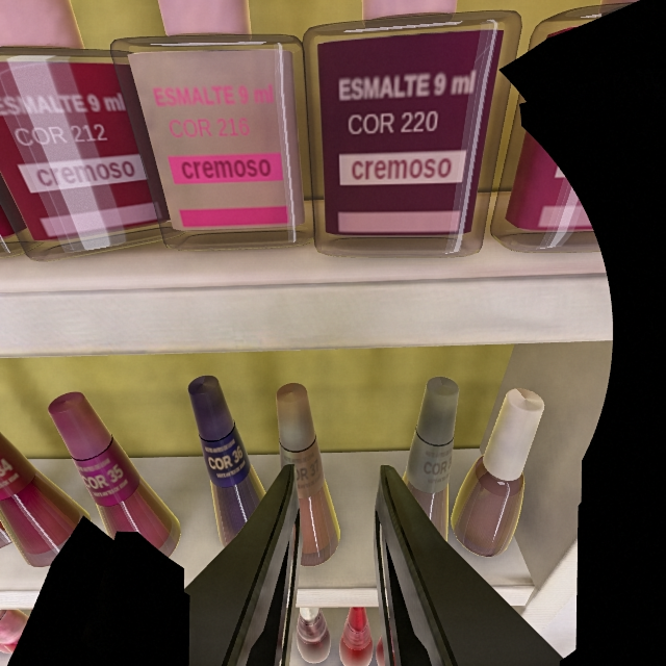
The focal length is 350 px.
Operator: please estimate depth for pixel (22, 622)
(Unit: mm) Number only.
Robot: 216
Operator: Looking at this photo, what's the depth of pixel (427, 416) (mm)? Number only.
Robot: 119
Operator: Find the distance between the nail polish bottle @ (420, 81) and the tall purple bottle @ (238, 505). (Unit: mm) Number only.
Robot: 153
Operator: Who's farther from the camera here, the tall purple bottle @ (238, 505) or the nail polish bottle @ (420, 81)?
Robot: tall purple bottle
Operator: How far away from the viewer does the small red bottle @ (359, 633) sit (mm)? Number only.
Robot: 197
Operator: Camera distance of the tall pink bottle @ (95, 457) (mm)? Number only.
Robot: 124
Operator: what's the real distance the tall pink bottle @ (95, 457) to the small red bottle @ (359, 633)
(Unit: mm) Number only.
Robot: 176
